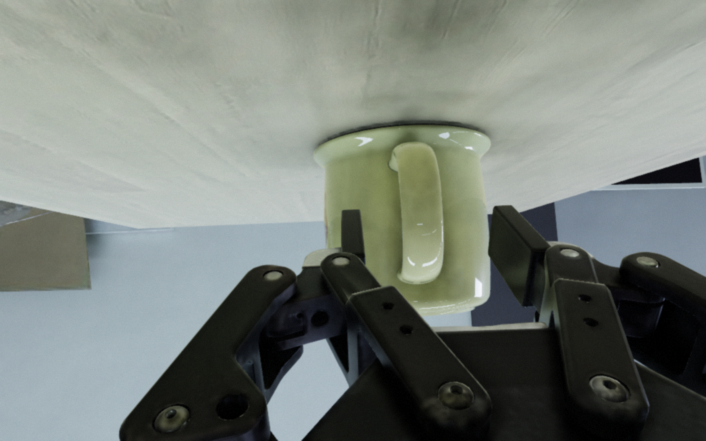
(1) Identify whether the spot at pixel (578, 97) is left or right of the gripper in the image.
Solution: Right.
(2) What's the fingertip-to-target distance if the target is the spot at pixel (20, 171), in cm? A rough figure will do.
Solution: 24 centimetres.
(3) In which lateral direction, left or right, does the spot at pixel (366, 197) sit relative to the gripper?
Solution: Left.
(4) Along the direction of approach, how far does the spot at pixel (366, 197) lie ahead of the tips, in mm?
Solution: 36 millimetres.
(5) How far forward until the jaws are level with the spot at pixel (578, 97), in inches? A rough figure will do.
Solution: 1 inch.
